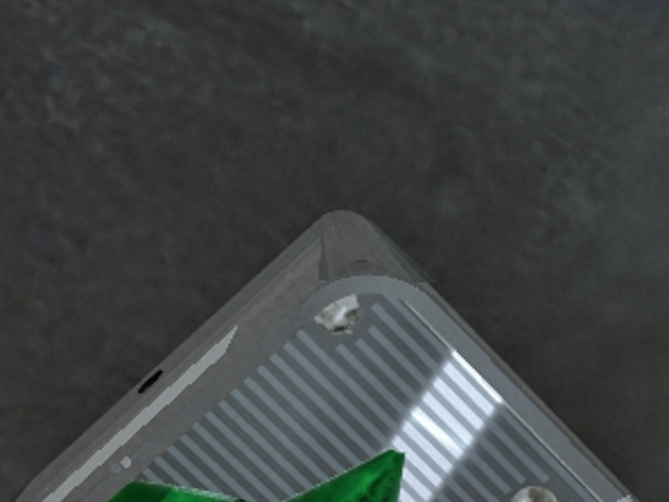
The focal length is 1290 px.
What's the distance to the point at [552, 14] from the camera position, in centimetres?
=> It's 21.1 cm away.
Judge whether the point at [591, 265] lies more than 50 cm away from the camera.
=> No
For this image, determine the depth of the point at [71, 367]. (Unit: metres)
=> Depth: 0.226 m.
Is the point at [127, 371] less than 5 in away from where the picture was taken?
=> No
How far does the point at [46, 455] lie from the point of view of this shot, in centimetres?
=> That's 23.1 cm.
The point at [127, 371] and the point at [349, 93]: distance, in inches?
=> About 2.5 in apart.
